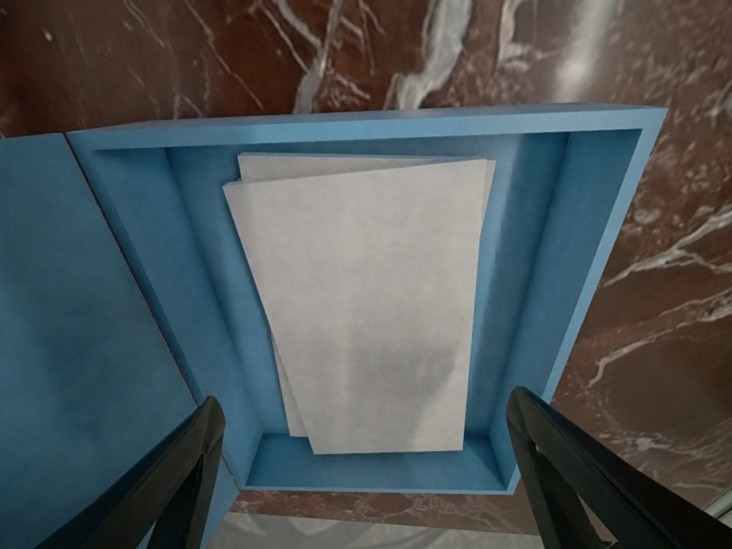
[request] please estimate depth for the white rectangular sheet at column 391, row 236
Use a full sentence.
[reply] In this image, the depth of the white rectangular sheet at column 391, row 236 is roughly 9.8cm.
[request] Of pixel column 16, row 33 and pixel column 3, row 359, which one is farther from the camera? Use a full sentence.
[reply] Between pixel column 3, row 359 and pixel column 16, row 33, the one lying at greater depth is pixel column 16, row 33.
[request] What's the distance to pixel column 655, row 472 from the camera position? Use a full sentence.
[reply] Pixel column 655, row 472 has a depth from the camera of 19.6cm.
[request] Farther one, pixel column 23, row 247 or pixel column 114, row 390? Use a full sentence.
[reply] Of the two, pixel column 23, row 247 and pixel column 114, row 390, the farther is pixel column 114, row 390.
